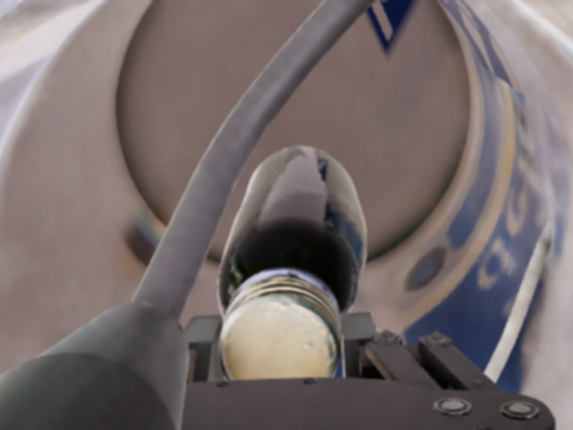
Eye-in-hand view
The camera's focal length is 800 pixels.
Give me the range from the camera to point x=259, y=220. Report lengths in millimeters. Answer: approximately 215 millimeters
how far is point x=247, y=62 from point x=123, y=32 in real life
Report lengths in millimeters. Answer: approximately 64 millimeters
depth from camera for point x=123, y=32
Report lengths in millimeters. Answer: approximately 360 millimeters
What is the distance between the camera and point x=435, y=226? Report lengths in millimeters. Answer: approximately 402 millimeters
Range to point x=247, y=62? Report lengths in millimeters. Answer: approximately 395 millimeters
